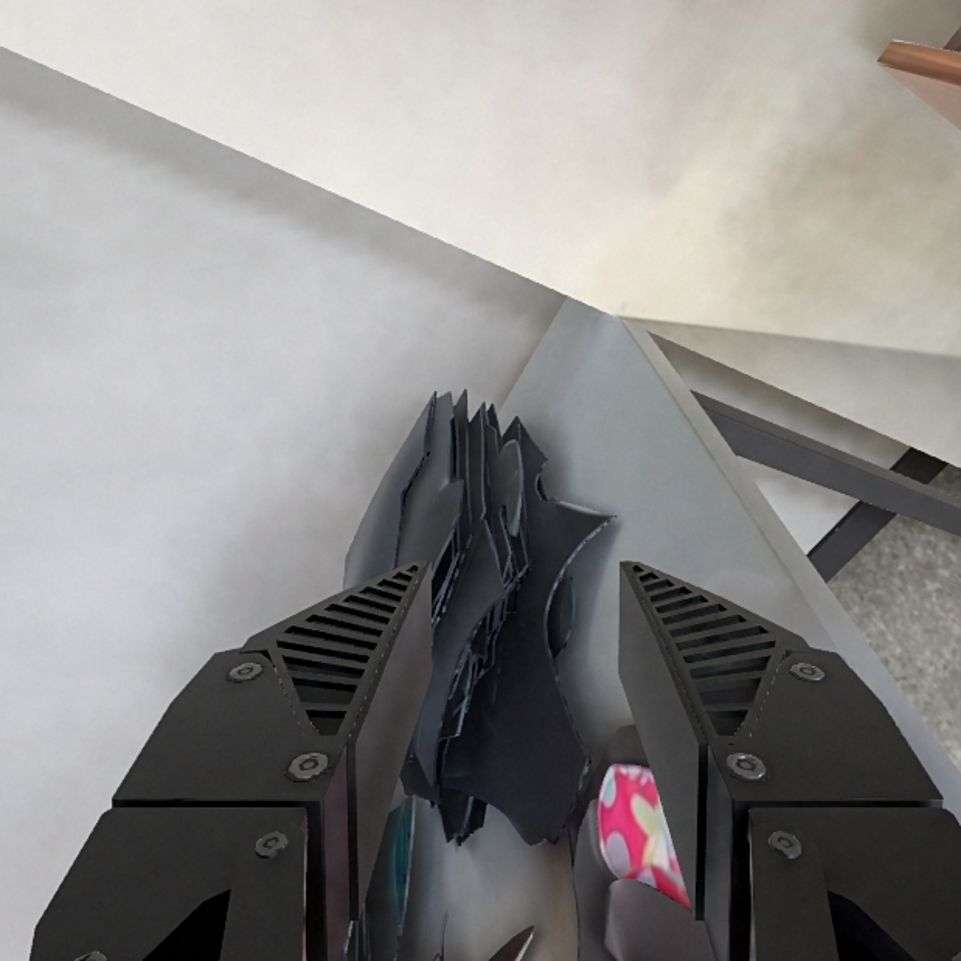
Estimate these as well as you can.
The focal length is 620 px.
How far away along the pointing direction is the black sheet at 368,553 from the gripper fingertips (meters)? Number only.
0.326
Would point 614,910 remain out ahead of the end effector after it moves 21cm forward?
Nope
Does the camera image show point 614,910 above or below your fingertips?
Below
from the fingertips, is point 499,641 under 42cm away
Yep
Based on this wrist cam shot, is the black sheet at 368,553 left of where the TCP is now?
Yep
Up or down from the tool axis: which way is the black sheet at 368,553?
down
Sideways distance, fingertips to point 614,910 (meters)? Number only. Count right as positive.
0.043
